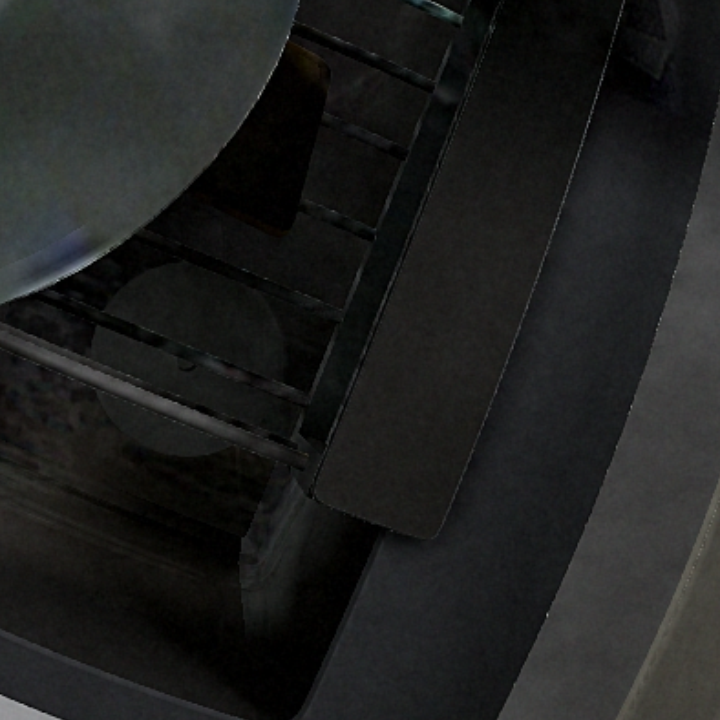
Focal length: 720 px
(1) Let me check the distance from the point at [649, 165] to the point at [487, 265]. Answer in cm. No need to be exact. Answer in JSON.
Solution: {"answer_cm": 8}
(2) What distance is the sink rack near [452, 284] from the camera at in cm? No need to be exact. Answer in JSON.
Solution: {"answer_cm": 21}
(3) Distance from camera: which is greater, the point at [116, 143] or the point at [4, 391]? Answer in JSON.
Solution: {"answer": "point at [4, 391]"}
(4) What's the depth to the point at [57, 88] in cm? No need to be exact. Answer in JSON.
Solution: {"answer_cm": 17}
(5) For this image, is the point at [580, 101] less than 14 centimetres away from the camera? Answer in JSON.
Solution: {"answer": false}
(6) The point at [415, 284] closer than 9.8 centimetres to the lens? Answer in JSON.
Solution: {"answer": false}
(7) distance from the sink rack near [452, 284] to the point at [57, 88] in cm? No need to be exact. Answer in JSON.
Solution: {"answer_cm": 13}
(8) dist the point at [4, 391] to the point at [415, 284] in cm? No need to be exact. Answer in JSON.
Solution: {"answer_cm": 28}
